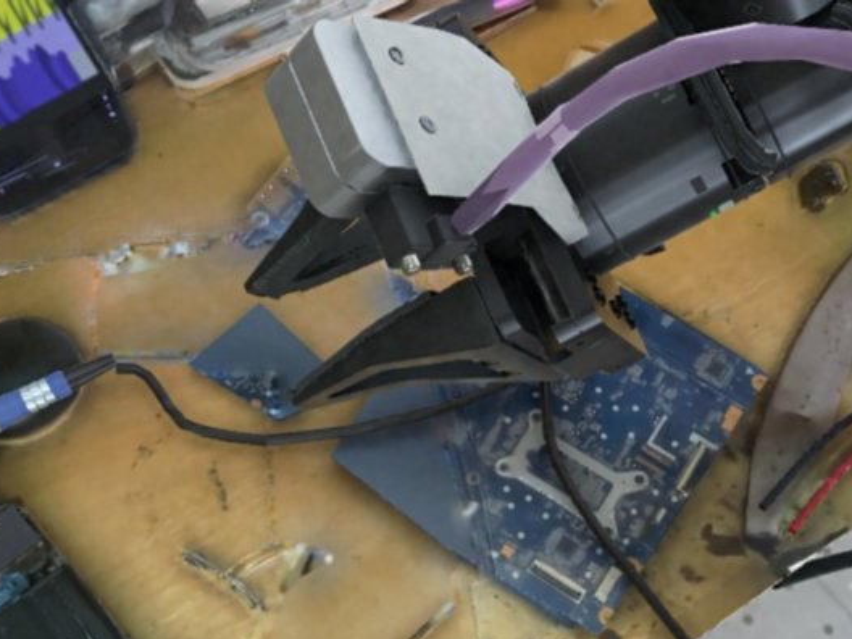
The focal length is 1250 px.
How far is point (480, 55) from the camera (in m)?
0.33
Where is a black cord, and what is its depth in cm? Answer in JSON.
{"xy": [547, 431], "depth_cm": 54.3}
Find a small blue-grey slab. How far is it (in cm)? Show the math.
Position in the image: (254, 355)
Opposite edges: (238, 396), (295, 335)
Apparent size = sqrt((295 - 238)**2 + (396 - 335)**2) = 83 px
Real size ~ 3.8 cm
Depth = focal length * real size / apparent size = 1250 * 3.8 / 83 = 57.2 cm
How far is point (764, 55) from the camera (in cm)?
21.7
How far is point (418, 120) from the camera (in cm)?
29.5
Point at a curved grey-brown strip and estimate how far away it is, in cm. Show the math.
Position in the image: (815, 346)
Opposite edges: (781, 366), (842, 392)
Apparent size = sqrt((842 - 781)**2 + (392 - 366)**2) = 66 px
Real size ~ 3.0 cm
Depth = focal length * real size / apparent size = 1250 * 3.0 / 66 = 56.8 cm
